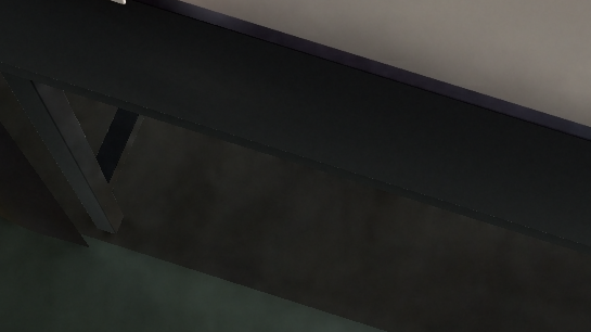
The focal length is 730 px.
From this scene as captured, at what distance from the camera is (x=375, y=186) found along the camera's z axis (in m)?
0.722

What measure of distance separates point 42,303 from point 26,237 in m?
0.135

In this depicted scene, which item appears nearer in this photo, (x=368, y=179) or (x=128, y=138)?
(x=368, y=179)

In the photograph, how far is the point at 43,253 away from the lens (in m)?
1.393

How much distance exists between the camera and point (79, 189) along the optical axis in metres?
1.204

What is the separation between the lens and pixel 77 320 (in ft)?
4.428

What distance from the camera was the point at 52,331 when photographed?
133.9 cm

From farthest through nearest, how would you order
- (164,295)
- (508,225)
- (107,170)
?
(164,295) → (107,170) → (508,225)

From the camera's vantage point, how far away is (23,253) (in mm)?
1391

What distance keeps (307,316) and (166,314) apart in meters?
0.266

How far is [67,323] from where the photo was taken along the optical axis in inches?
53.01

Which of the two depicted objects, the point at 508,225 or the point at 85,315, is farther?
the point at 85,315

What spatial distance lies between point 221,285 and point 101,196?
0.297 metres

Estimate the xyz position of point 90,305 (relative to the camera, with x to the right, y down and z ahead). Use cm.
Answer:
(-38.3, 26.1, 136.2)

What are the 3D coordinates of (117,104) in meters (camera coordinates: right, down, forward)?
(-0.179, -0.061, 0.734)

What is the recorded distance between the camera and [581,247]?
2.313 feet

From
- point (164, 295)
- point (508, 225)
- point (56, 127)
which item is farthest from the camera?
point (164, 295)

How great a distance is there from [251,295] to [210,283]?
0.080 meters

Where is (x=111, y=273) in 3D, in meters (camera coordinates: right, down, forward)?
(-0.351, 0.205, 1.387)

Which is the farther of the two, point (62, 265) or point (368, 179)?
point (62, 265)

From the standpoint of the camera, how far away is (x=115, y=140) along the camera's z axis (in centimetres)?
129.7

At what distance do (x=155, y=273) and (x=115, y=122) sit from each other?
302mm

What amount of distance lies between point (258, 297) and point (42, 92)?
64.7 centimetres
